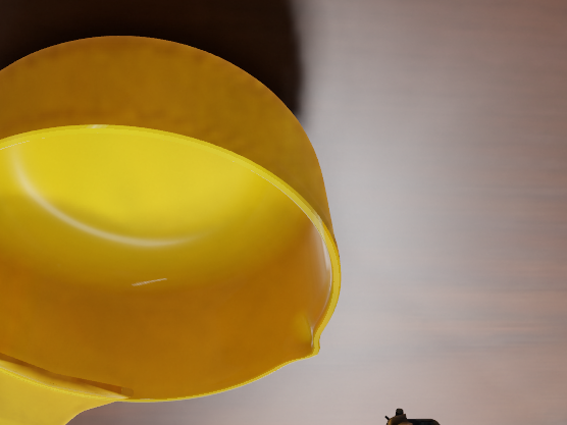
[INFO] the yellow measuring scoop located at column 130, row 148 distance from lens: 0.14 m.
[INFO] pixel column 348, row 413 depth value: 0.21 m.
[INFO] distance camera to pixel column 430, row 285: 0.18 m.
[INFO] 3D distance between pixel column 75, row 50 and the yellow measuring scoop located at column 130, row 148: 0.03 m.
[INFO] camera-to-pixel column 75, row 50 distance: 0.12 m.
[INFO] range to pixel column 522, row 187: 0.17 m.
